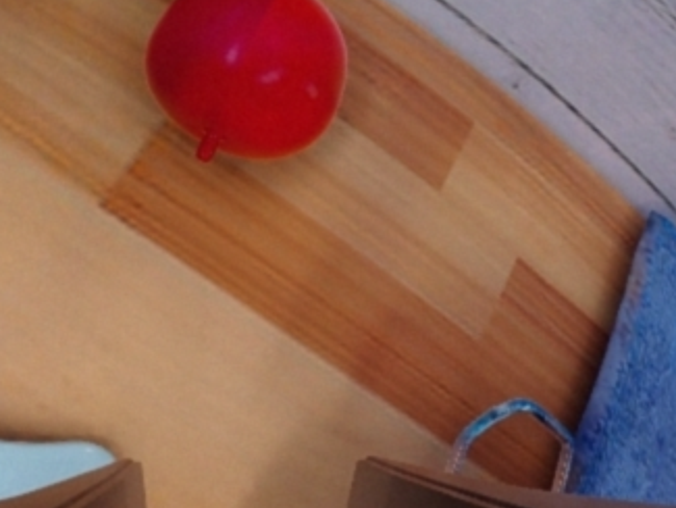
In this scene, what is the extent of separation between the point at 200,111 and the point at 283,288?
0.165 ft

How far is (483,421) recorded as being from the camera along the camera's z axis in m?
0.14

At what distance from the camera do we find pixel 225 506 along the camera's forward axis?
0.14 meters

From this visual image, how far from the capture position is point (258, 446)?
0.15 m

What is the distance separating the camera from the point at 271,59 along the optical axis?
126 mm

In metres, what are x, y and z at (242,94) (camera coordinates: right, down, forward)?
(-0.018, -0.032, 0.128)

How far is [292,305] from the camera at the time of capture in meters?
0.16

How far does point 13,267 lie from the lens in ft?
0.46

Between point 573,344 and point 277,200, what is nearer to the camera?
point 277,200

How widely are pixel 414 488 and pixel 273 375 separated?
9.5cm

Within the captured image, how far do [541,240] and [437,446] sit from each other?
0.07m

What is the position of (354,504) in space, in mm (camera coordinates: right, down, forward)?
(3, 35, 89)

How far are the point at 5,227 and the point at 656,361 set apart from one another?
191mm

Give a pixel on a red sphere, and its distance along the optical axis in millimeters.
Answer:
(242, 42), 124 millimeters

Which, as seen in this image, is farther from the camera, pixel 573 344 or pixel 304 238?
pixel 573 344

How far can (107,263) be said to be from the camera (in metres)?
0.15

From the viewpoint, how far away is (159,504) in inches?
5.47

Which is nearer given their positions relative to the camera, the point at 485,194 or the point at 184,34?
the point at 184,34
